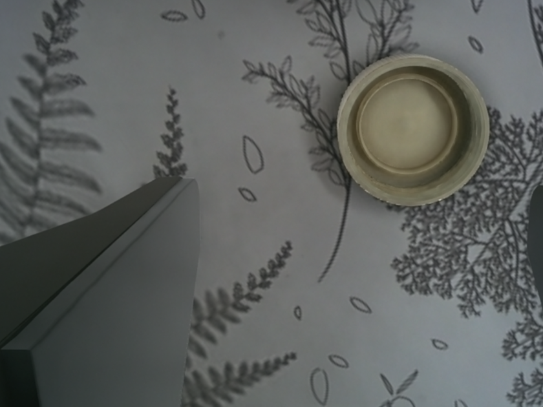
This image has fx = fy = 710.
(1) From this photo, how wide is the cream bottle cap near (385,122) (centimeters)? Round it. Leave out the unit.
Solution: 3
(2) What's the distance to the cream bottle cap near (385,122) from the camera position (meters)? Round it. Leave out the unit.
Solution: 0.16
